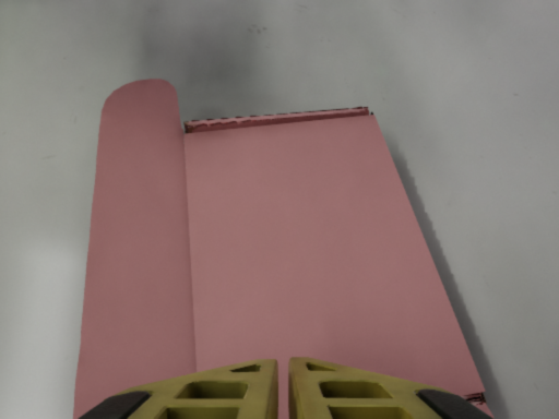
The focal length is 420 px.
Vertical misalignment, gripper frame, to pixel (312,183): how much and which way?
Up by 27 millimetres.
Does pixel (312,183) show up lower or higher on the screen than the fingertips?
Higher.
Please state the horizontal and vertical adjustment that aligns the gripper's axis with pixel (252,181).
Left by 14 millimetres and up by 28 millimetres.
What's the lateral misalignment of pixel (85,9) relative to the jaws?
Left by 157 millimetres.
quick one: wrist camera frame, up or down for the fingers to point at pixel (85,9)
Up.
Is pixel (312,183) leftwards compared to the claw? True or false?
False.
